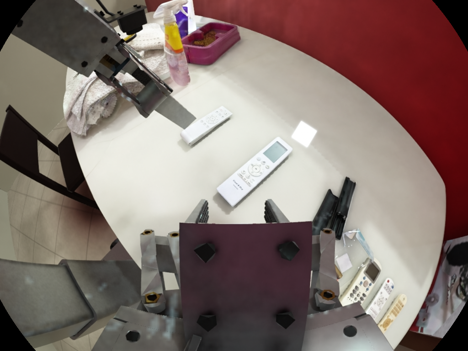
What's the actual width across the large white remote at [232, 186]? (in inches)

2

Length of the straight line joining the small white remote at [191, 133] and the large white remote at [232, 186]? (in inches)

6

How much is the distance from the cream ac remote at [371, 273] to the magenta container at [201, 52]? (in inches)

30

